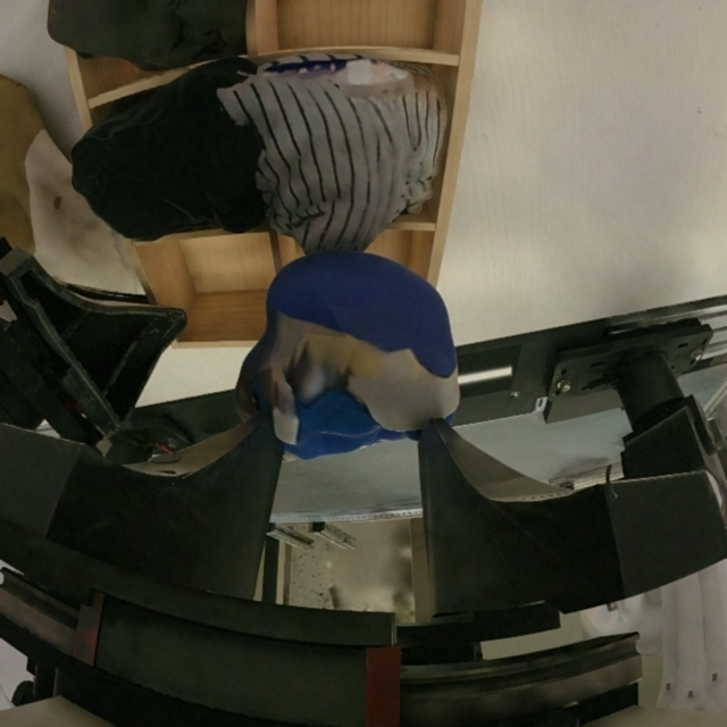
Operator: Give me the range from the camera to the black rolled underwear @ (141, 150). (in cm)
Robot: About 9.8 centimetres.
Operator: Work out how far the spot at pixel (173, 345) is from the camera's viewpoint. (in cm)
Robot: Maybe 21.4 centimetres.
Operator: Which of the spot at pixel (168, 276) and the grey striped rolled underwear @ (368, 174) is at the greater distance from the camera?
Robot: That's the spot at pixel (168, 276).
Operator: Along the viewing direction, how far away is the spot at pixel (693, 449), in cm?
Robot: The spot at pixel (693, 449) sits about 18.5 centimetres away.
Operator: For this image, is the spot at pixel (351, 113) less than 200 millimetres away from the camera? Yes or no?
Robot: Yes.
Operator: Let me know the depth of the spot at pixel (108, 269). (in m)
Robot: It's roughly 0.210 metres from the lens.
